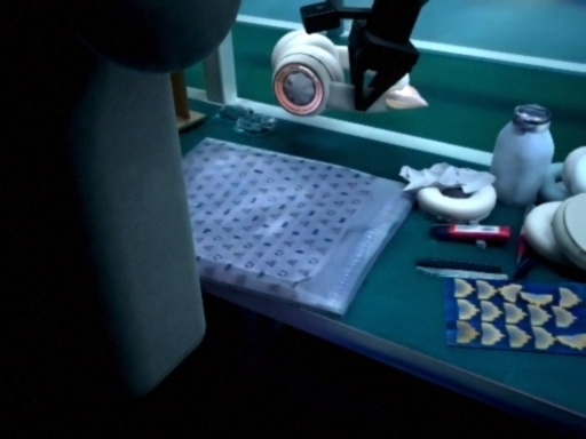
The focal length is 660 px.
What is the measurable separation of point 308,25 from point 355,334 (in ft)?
1.210

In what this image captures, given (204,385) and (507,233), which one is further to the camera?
(204,385)

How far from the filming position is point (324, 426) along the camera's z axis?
4.816 feet

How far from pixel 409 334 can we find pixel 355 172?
0.940 feet

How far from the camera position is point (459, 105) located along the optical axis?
3.565ft

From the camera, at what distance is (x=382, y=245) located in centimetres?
74.1

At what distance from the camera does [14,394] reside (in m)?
0.411

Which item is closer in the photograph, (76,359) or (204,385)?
(76,359)

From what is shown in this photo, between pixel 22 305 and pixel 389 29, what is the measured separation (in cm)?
54.8

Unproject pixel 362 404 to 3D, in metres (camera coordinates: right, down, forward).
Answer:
(0.134, 0.357, 1.276)

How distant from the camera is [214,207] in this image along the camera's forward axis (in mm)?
807

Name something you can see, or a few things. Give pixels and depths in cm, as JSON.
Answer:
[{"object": "crumpled white sheet", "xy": [437, 180], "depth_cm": 80.8}, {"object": "blue sticker sheet", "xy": [540, 314], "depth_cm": 64.1}, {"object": "white cat ear headphones", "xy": [297, 70], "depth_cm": 84.3}, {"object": "red glue tube", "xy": [481, 231], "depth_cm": 74.1}, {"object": "white bottle", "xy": [517, 158], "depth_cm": 77.4}]

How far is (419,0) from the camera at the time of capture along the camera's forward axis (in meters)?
0.775

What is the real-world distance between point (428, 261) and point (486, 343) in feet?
0.431

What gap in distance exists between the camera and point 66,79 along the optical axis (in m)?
0.344

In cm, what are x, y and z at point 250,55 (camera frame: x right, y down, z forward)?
(-8.7, -33.1, 133.2)

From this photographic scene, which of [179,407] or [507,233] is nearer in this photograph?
[507,233]

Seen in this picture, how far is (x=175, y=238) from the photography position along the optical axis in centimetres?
45.2
